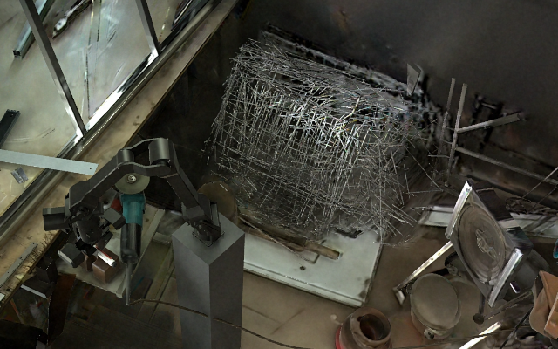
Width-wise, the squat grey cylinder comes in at 0.17 metres.
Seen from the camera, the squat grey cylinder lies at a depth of 2.72 metres.
